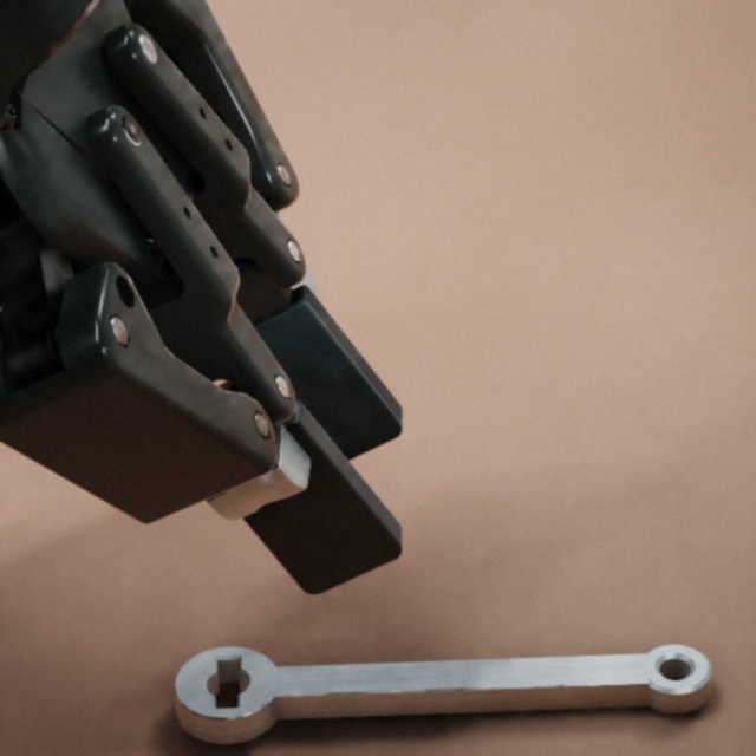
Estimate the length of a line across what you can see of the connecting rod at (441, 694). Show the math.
True span ≈ 11.0 cm
Edges: (174, 696), (709, 693)
Span in pixels = sqrt((709 - 174)^2 + (696 - 693)^2) = 535 px
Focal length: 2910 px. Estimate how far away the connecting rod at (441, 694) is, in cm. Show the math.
Distance from the camera = focal length * true span / span in pixels = 2910 * 11.0 / 535 = 59.8 cm
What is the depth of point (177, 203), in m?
0.506
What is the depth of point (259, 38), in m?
0.827
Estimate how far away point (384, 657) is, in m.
0.620
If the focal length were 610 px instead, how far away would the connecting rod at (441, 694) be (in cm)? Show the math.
Distance from the camera = focal length * true span / span in pixels = 610 * 11.0 / 535 = 12.5 cm
